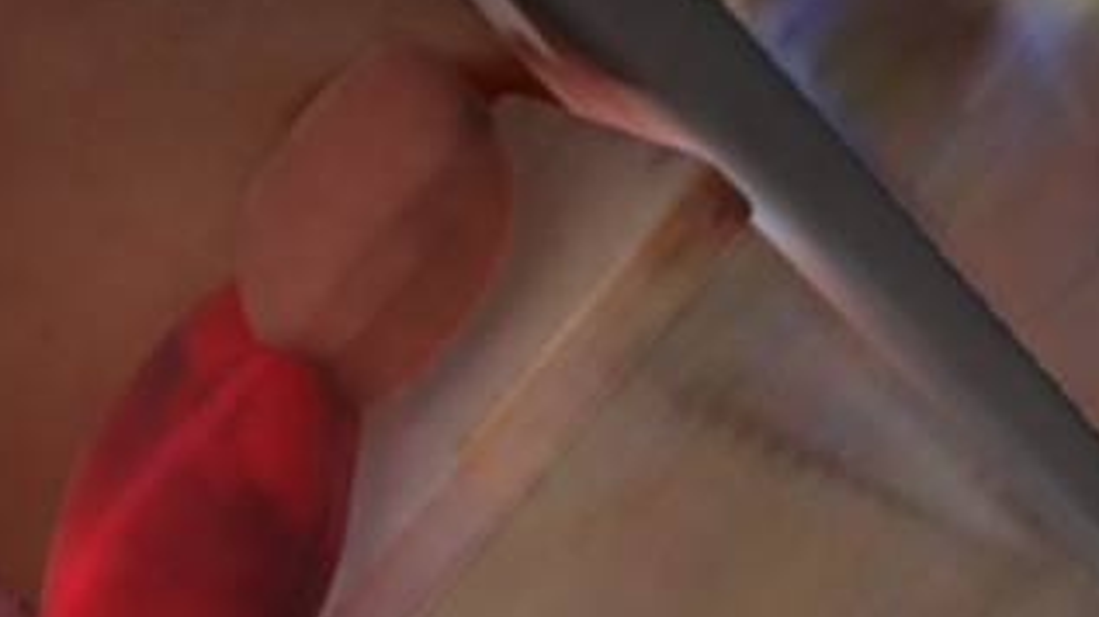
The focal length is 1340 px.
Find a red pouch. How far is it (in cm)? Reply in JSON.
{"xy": [254, 514], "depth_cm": 38.5}
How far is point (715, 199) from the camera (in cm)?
42.7
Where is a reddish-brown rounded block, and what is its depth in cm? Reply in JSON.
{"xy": [348, 261], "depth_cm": 43.1}
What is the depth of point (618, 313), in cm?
42.9
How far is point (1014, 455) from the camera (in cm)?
54.4
